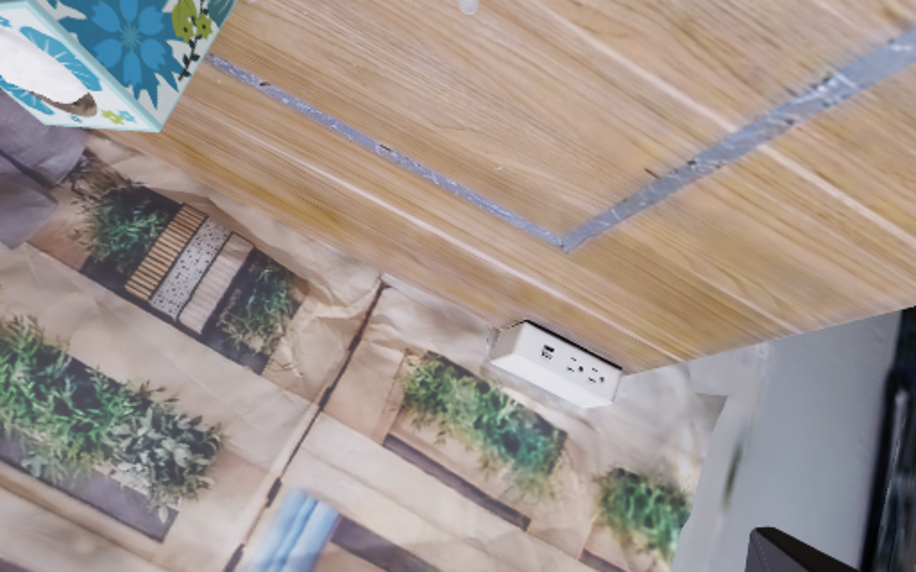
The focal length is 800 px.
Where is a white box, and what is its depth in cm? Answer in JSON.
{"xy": [537, 363], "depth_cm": 91.6}
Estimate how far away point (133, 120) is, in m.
0.498
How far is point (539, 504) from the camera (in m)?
0.949
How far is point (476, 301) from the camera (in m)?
0.933
